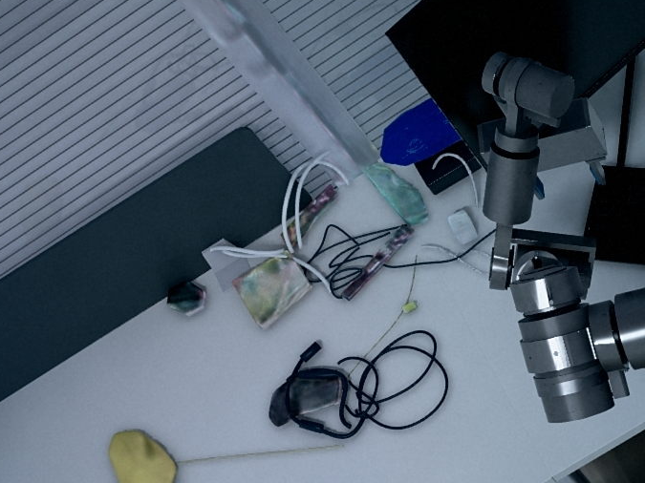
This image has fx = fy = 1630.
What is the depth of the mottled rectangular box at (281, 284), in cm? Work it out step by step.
Actual size ≈ 10.0 cm
Endpoints: (246, 306), (303, 271)
Size in the image = √((303 − 246)² + (306 − 271)²) = 67 px
Depth = focal length × actual size / size in the image = 1630 × 10.0 / 67 = 243.3 cm
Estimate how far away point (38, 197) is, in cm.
227.6
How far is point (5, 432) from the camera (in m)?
2.542
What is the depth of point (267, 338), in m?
2.414
